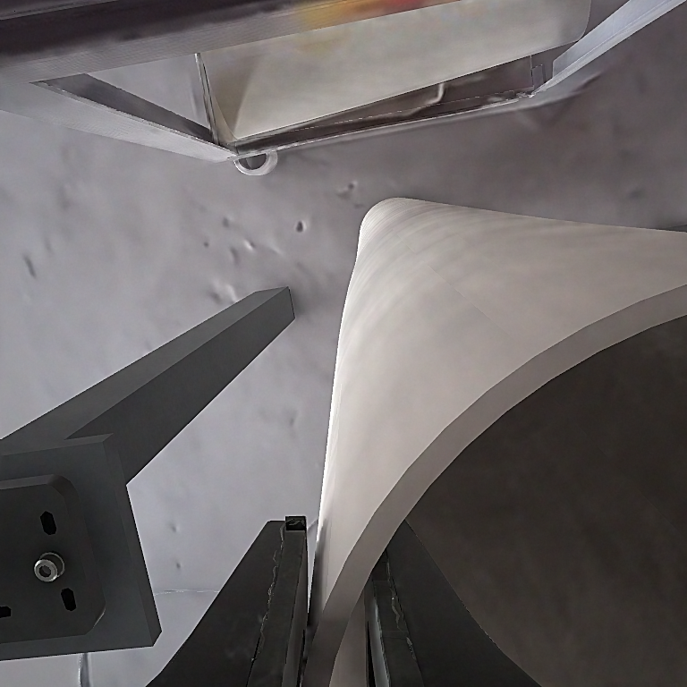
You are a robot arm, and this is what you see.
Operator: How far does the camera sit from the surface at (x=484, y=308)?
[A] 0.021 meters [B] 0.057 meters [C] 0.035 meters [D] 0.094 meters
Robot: D
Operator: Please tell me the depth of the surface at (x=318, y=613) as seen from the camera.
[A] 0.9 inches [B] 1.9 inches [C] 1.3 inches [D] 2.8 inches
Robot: D
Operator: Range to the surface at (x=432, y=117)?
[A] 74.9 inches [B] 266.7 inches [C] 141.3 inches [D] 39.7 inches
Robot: D
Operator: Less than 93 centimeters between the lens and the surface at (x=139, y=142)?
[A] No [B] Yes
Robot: B
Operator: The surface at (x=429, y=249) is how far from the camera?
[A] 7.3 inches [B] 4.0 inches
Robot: A
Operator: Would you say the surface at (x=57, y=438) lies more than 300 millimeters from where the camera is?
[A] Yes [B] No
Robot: A
